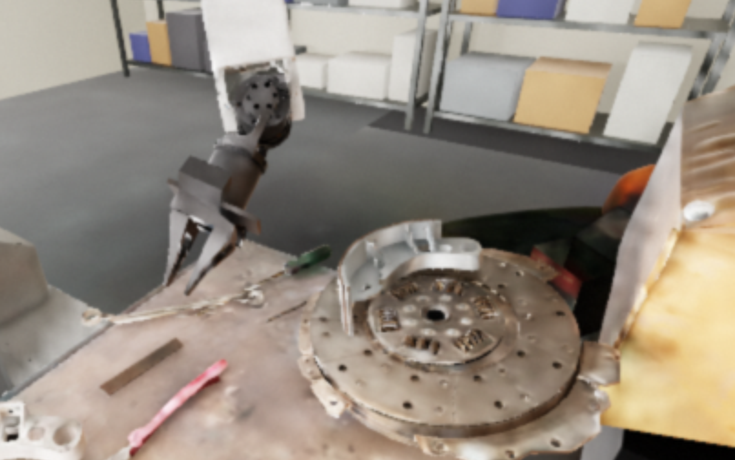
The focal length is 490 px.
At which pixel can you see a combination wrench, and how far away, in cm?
[157,313], 66.7 cm

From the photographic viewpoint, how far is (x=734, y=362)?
1.903 feet

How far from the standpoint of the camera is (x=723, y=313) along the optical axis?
57.2 centimetres

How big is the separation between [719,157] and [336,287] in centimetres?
49.1

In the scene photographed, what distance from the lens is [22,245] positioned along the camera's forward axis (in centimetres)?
78.1

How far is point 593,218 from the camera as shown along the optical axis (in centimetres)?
161.2

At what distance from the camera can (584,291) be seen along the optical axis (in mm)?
1182

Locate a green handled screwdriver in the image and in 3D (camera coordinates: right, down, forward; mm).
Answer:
(298, 265), at (-117, 59, 784)

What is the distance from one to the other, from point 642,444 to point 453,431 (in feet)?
1.157

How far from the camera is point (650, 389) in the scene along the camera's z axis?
0.645 m

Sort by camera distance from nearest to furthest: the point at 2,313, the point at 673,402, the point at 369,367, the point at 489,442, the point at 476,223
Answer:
the point at 489,442
the point at 369,367
the point at 673,402
the point at 2,313
the point at 476,223

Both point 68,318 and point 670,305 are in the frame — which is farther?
point 68,318

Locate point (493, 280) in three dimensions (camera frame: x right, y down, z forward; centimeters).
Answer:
(15.4, 6.7, 66.5)

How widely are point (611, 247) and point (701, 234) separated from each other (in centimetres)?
73.0

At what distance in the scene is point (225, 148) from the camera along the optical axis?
514 mm

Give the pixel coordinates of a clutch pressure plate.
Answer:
(486, 444)

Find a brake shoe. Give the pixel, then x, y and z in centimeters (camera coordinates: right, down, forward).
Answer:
(394, 245), at (2.9, 2.2, 65.1)

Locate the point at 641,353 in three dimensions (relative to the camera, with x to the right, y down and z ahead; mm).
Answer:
(316, 149, 638)

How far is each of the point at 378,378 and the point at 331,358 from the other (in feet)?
0.196

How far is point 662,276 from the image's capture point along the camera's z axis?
0.597m

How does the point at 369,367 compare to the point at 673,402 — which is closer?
the point at 369,367
